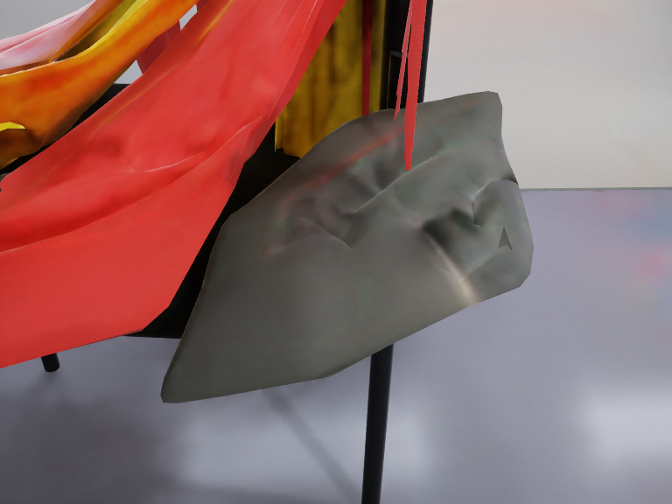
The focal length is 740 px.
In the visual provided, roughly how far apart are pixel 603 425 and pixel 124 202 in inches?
29.55

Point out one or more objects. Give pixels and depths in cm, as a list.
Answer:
- grey shirt (352,246): 48.8 cm

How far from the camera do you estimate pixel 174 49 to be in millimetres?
580

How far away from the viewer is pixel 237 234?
52.1cm

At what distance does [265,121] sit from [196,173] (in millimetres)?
58

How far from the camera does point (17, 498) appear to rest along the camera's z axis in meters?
0.89

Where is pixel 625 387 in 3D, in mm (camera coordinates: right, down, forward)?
(412, 193, 1049)

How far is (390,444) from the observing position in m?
0.96

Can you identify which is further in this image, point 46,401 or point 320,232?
point 46,401

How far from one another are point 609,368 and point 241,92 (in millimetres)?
790

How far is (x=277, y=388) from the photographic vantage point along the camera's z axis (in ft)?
3.39

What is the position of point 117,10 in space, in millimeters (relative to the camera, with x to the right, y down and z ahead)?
(-200, -220, 673)

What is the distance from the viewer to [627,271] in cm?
126.6

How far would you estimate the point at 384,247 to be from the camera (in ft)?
1.57

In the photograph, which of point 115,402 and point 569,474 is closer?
point 569,474

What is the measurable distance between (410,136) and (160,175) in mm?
173

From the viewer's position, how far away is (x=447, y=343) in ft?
3.66

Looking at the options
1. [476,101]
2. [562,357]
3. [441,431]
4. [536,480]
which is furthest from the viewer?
[562,357]
